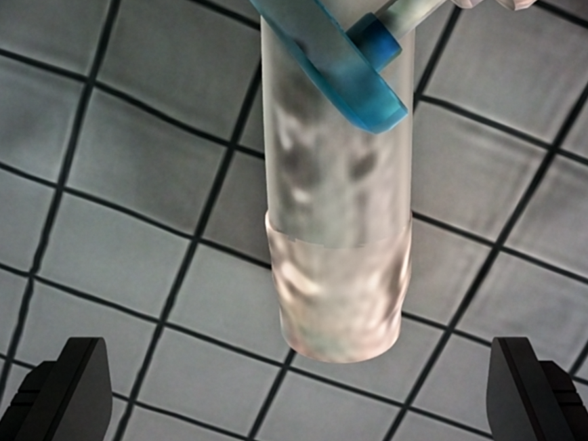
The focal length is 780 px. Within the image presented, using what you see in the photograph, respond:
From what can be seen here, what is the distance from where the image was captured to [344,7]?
18.9cm

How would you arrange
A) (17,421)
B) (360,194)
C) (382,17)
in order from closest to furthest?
1. (17,421)
2. (382,17)
3. (360,194)

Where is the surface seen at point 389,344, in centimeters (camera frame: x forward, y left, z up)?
(24.0, -3.0, -3.8)

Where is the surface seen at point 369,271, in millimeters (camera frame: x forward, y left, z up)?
(222, -22, -15)

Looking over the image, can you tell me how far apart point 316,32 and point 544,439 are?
90mm

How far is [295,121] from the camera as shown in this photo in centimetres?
20.5

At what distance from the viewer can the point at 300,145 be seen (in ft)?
0.68

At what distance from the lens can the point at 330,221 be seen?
21.3 centimetres

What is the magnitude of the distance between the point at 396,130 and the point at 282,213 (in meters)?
0.04

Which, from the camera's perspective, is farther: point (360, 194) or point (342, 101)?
point (360, 194)

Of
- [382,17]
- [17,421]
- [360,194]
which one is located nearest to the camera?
[17,421]

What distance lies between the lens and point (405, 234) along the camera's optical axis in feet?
0.75

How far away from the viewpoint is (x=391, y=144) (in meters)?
0.21

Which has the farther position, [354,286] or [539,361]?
[354,286]

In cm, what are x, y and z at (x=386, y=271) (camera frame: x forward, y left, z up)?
(22.5, -2.7, -1.5)

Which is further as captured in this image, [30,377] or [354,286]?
[354,286]

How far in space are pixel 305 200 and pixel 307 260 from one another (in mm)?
18

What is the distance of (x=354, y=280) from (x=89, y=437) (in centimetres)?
8.9

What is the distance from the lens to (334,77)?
0.16 metres

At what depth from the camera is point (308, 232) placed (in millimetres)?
217

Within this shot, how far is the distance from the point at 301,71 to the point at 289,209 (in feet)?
0.13

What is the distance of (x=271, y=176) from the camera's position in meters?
0.22

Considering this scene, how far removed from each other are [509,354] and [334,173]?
0.232ft
